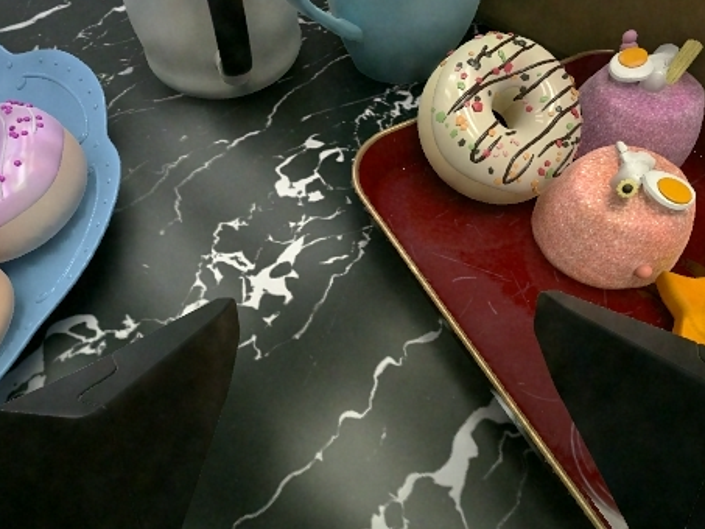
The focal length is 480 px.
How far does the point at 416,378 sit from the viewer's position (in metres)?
0.171

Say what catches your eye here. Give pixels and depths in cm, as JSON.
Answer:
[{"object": "white donut", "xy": [497, 150], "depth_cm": 18.1}, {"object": "purple donut", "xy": [38, 182], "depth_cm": 17.4}, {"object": "pink round pastry", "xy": [645, 220], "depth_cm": 16.5}]

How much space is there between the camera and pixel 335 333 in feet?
0.595

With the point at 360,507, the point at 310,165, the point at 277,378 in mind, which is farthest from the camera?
the point at 310,165

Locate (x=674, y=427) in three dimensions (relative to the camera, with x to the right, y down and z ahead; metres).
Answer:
(0.047, 0.024, 0.070)

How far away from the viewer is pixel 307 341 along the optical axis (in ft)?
0.589

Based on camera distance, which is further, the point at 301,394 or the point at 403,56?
the point at 403,56

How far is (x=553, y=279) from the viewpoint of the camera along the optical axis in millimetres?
188

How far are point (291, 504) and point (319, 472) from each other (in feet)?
0.043

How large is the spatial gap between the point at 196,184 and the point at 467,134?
125 mm

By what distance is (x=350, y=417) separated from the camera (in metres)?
0.164

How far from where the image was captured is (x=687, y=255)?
0.194 meters

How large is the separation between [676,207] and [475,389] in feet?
0.298

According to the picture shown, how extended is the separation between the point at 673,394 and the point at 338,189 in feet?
0.552

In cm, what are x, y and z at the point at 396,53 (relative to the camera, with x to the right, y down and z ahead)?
(2.1, -10.2, 23.2)

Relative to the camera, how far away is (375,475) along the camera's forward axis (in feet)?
0.506

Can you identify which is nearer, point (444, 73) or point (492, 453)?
point (492, 453)

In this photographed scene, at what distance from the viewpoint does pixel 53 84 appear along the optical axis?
0.239m
